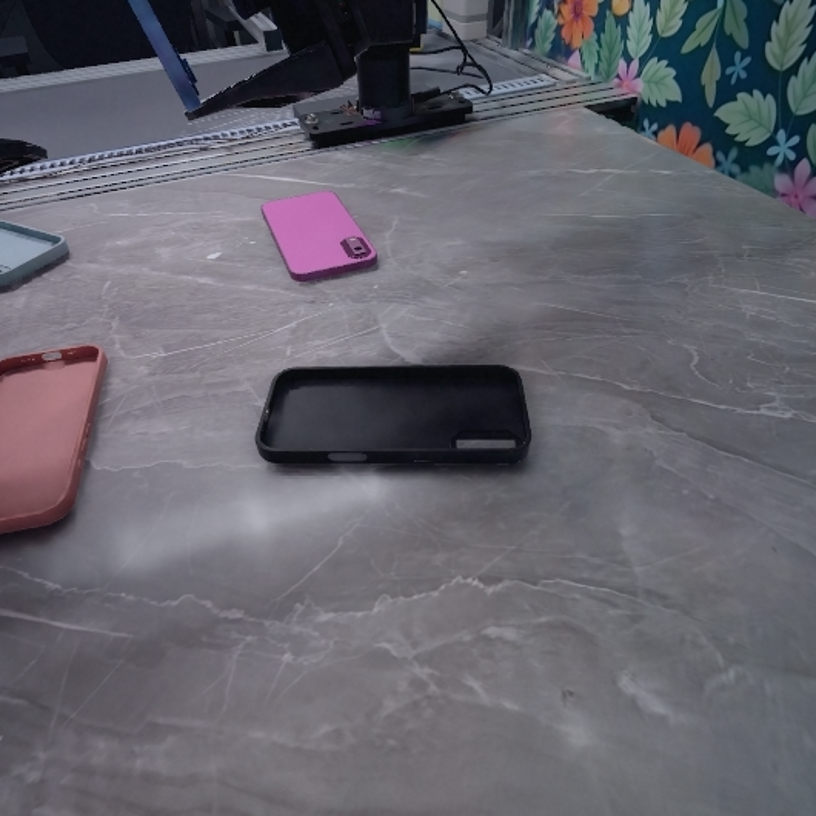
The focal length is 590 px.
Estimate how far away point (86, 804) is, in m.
0.211
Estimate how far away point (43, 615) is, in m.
0.266
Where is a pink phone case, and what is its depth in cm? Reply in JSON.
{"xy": [30, 450], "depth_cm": 34.1}
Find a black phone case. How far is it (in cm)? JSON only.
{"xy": [494, 408], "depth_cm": 34.4}
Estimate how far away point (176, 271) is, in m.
0.490
